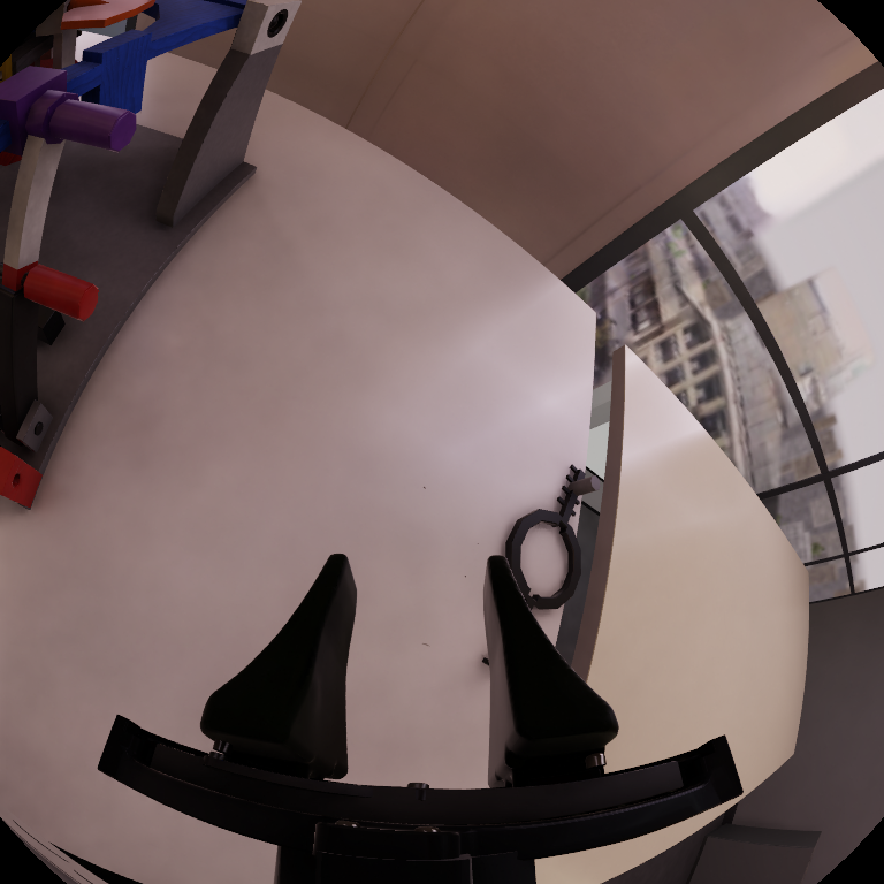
Give me the range from the camera to point [660, 577]. No need to be exact.
Answer:
about 42 centimetres
Fingertips to the red cylinder near [55, 291], what's the distance? No need to be exact.
Answer:
about 19 centimetres
Are my finger tips less than 24 centimetres off from point [650, 495]?
Answer:
no
Left of the end effector or right of it, where's the purple rod near [113, 134]?
Answer:
left
How much lateral travel brings the tool tip in line with point [153, 302]? No need to be exact.
Answer:
left by 19 centimetres
